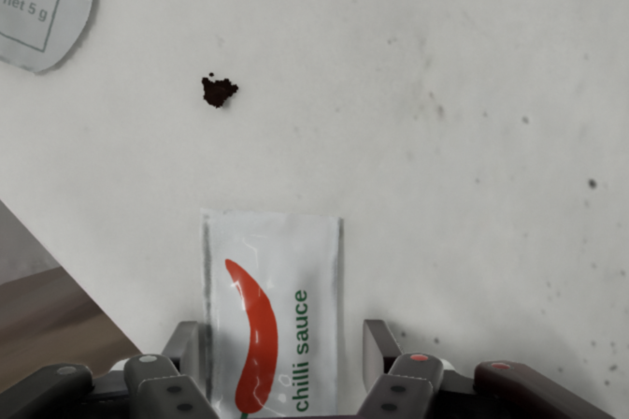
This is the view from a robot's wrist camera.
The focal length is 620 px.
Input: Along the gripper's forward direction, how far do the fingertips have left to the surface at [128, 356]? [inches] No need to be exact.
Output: roughly 5 inches
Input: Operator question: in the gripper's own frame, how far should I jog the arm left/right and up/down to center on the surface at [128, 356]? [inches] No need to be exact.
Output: left by 3 inches / down by 2 inches
